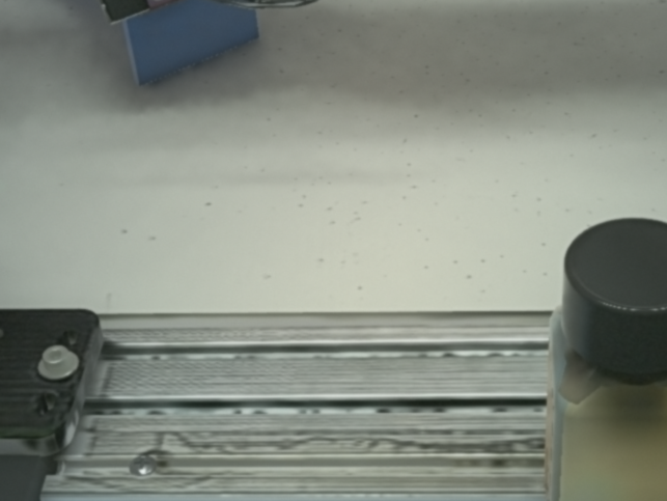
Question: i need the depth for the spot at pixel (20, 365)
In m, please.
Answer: Approximately 0.494m.

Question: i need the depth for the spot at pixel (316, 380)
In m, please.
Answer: Approximately 0.502m.

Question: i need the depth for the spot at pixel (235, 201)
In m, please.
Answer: Approximately 0.599m.

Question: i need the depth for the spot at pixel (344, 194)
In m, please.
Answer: Approximately 0.597m.

